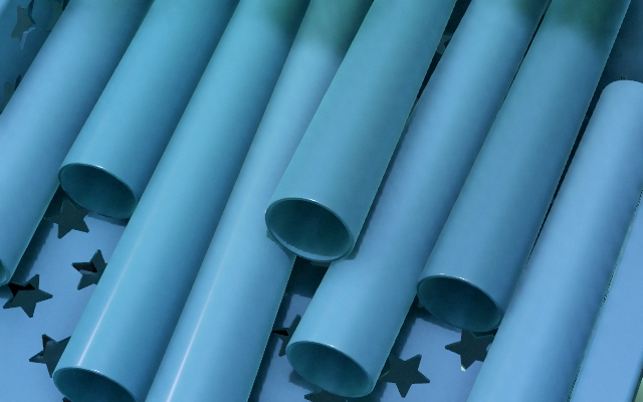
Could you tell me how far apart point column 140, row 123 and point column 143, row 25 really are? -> 3.3 cm
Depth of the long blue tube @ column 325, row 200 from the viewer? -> 41.9 cm
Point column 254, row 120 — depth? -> 46.0 cm
